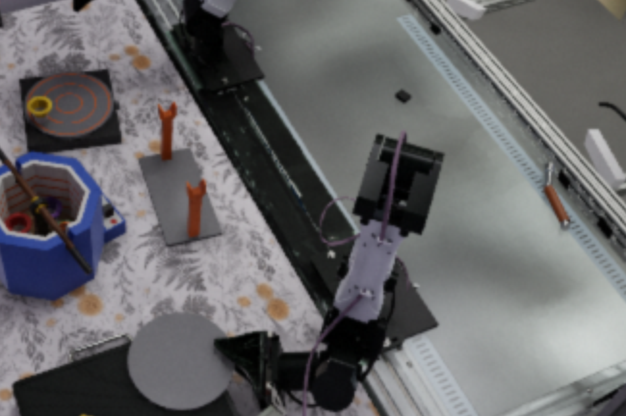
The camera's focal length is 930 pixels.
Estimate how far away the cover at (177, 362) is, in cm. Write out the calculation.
Actual size ≈ 13.7 cm
Edge pixels: (130, 375), (219, 351)
Size in the image = √((219 - 130)² + (375 - 351)²) = 92 px
Depth = focal length × actual size / size in the image = 930 × 13.7 / 92 = 138.5 cm
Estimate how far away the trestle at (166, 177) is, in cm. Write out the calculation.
Actual size ≈ 10.2 cm
Edge pixels: (146, 184), (198, 167)
Size in the image = √((198 - 146)² + (184 - 167)²) = 55 px
Depth = focal length × actual size / size in the image = 930 × 10.2 / 55 = 172.5 cm
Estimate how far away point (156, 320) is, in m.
1.422
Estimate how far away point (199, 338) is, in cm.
140.6
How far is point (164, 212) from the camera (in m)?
1.628
